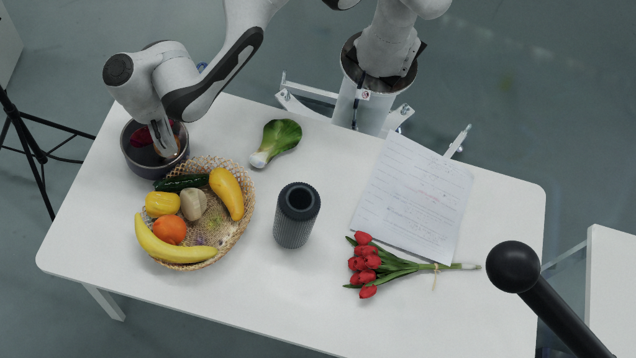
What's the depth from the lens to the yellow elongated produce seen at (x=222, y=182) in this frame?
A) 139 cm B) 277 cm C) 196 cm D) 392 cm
A
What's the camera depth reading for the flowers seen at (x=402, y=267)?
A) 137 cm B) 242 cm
A
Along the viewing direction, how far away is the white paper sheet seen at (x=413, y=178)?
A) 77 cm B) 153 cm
B
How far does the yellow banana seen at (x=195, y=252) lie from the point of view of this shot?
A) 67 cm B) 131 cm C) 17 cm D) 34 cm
B
